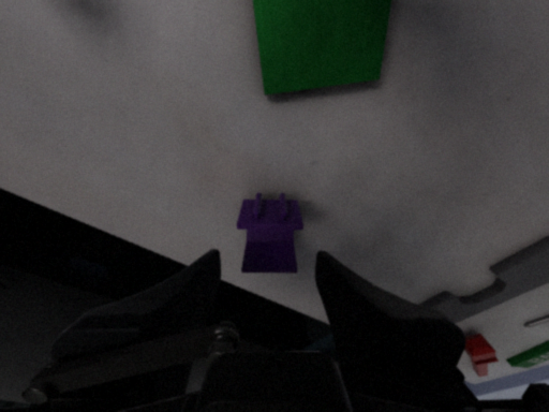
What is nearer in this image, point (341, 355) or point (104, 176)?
point (341, 355)

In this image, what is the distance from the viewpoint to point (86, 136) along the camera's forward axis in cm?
12.4

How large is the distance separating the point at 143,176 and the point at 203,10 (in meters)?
0.111

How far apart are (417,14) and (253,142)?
109 millimetres

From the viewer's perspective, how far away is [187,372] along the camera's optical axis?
0.247ft

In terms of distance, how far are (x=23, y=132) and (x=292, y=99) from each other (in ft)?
0.595

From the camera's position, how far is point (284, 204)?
0.118m

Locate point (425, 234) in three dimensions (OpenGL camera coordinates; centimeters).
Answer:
(14.4, -2.7, -17.3)

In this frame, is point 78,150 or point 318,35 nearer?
point 318,35

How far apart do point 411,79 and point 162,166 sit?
0.571 feet

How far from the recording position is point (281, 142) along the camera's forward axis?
12.7 centimetres

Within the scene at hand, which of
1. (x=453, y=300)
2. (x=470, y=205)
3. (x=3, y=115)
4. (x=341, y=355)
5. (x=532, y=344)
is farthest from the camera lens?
(x=532, y=344)

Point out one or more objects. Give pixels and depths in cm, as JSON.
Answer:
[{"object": "purple curved bracket", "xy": [272, 252], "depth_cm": 14.2}]

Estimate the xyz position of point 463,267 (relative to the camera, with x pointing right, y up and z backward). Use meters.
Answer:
(0.207, -0.067, -0.199)

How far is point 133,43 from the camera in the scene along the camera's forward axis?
0.099 metres

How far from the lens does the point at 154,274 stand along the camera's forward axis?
35.7 centimetres

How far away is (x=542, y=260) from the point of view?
17.8 cm

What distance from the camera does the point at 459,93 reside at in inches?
4.43
